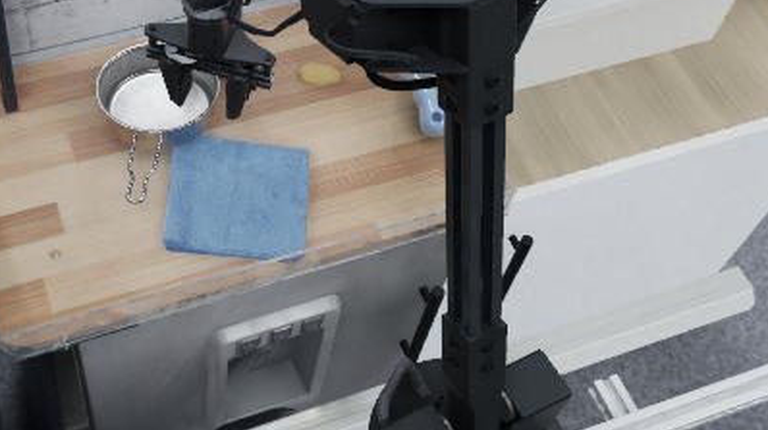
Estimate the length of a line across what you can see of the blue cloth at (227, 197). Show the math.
Physical size: about 10.7 cm
Opposite edges: (167, 191), (306, 206)
Apparent size = sqrt((306 - 167)^2 + (206 - 191)^2) = 140 px
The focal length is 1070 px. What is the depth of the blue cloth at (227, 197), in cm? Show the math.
Distance from the camera = focal length * physical size / apparent size = 1070 * 10.7 / 140 = 81.8 cm
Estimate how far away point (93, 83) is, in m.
0.890
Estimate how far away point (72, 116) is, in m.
0.869
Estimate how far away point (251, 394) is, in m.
1.052
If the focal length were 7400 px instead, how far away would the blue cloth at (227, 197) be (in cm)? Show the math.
Distance from the camera = focal length * physical size / apparent size = 7400 * 10.7 / 140 = 565.6 cm
